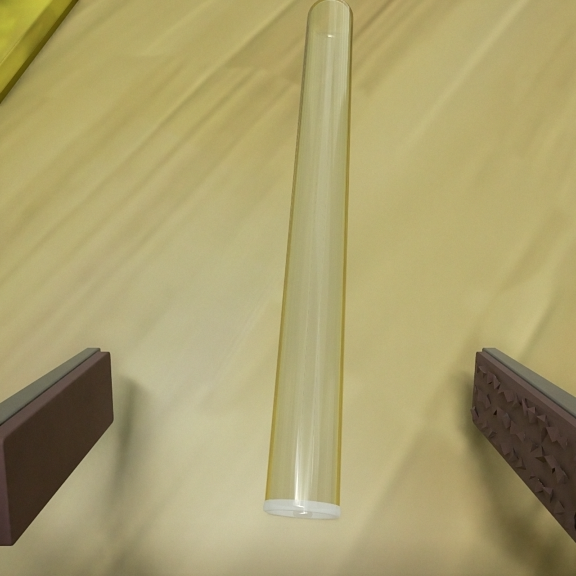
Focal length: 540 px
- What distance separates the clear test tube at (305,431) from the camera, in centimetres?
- About 13.9 cm.
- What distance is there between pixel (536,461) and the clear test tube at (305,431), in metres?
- Roughly 0.055 m in a straight line.
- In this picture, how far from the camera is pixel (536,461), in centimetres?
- That's 10.6 cm.
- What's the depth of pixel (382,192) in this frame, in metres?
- I'd say 0.197 m.
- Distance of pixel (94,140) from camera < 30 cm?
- Yes
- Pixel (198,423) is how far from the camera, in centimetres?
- Approximately 16.1 cm.
